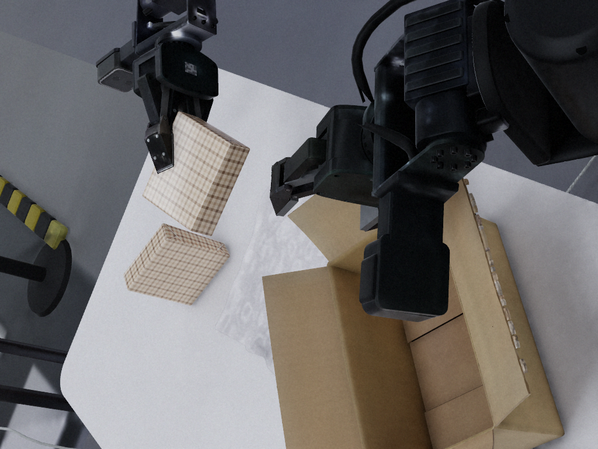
Operator: What is the depth separation between point (595, 306) and the beige plaid box seen at (170, 276), the farther of the two? I need it in centimeters. Answer in JSON.
Robot: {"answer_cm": 41.5}
Operator: What is the depth separation between point (562, 22) and point (197, 209), the farther of the two? I need it in centimeters. Answer in JSON.
Robot: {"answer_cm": 44.1}
Operator: What is the depth separation between point (412, 130) and point (83, 389), the farther of the two? I need it in centimeters. Answer in JSON.
Robot: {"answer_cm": 83.1}
Operator: What is the depth separation between point (487, 126) and point (143, 69), the farther of the two? I need it in centimeters. Answer in JSON.
Robot: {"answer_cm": 45.4}
Operator: Please determine how far apart point (143, 69) and point (412, 130) are. I need it in centimeters. Answer in JSON.
Robot: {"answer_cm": 45.9}
